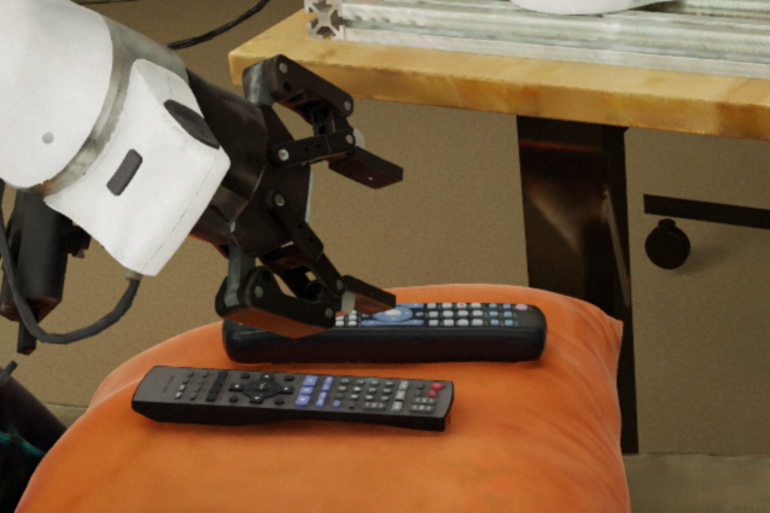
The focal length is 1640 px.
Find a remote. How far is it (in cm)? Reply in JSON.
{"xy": [299, 396], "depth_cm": 98.2}
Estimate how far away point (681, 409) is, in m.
2.267
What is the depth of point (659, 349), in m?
2.423
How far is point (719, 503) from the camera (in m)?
1.261
